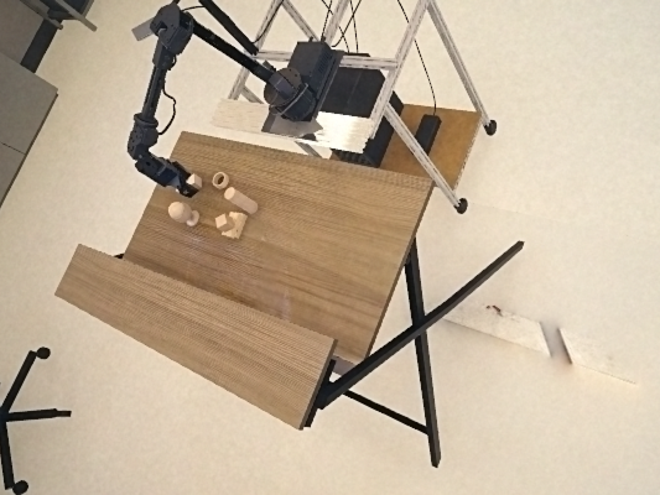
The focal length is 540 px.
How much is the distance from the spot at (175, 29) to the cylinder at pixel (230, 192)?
about 37 cm
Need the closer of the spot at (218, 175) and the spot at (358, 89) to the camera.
the spot at (218, 175)
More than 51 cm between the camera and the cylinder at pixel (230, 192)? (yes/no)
yes
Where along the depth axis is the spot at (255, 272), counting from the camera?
about 126 cm
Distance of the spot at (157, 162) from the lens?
about 120 cm
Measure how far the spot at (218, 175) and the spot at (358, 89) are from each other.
about 53 cm
